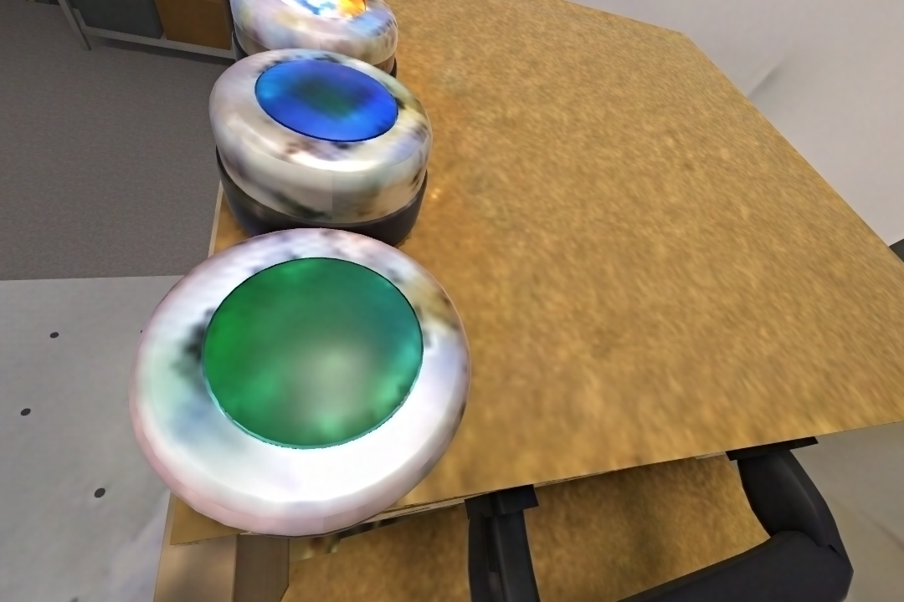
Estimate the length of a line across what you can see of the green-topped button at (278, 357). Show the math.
Actual size ~ 6.4 cm
Edges: (198, 265), (401, 497)
Size in pixels = sqrt((401 - 198)**2 + (497 - 265)**2) = 308 px
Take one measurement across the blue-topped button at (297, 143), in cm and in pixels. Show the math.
Actual size ~ 6.3 cm
Edges: (214, 137), (430, 153)
Size in pixels = sqrt((430 - 214)**2 + (153 - 137)**2) = 217 px
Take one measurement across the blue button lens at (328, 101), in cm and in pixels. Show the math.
Actual size ~ 4.2 cm
Edges: (257, 87), (396, 115)
Size in pixels = sqrt((396 - 257)**2 + (115 - 87)**2) = 142 px
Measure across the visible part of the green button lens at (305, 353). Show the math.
Actual size ~ 4.1 cm
Edges: (205, 353), (421, 353)
Size in pixels = 421 - 205 = 216 px
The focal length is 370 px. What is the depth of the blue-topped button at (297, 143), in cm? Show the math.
Depth = focal length * actual size / size in pixels = 370 * 6.3 / 217 = 10.7 cm
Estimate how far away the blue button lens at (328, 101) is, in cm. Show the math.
Depth = focal length * actual size / size in pixels = 370 * 4.2 / 142 = 10.9 cm
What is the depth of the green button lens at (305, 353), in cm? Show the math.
Depth = focal length * actual size / size in pixels = 370 * 4.1 / 216 = 7.0 cm
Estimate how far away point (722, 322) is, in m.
0.170
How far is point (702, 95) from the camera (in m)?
0.316
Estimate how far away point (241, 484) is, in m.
0.061
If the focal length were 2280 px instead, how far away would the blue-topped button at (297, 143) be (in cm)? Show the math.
Depth = focal length * actual size / size in pixels = 2280 * 6.3 / 217 = 66.2 cm
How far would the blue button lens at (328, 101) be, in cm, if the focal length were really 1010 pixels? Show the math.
Depth = focal length * actual size / size in pixels = 1010 * 4.2 / 142 = 29.9 cm
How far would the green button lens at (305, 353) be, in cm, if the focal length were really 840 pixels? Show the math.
Depth = focal length * actual size / size in pixels = 840 * 4.1 / 216 = 15.9 cm
